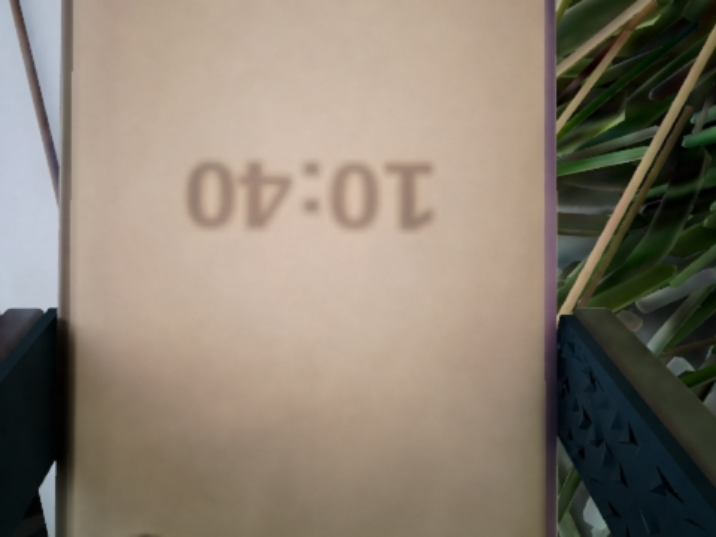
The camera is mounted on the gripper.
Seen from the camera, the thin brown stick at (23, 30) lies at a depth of 21.3 cm.
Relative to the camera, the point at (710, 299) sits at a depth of 16.4 cm.
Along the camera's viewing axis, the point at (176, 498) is 9.5 cm out.
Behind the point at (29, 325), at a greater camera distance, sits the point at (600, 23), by 7.0 cm.
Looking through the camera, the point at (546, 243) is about 10.1 cm away.
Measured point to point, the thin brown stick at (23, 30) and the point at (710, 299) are 22.2 cm apart.
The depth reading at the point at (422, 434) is 9.8 cm.
